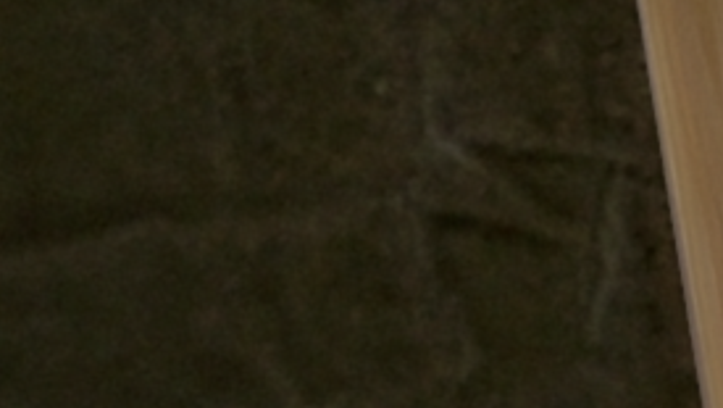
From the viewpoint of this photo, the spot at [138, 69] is 0.80 metres away.
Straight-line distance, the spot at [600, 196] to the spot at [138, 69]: 0.20 metres.
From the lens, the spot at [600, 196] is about 0.79 metres away.
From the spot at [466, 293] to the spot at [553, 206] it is 0.05 metres.
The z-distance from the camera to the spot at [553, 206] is 0.79 metres.
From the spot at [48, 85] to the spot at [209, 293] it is 0.11 metres.
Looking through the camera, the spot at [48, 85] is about 0.80 metres away.
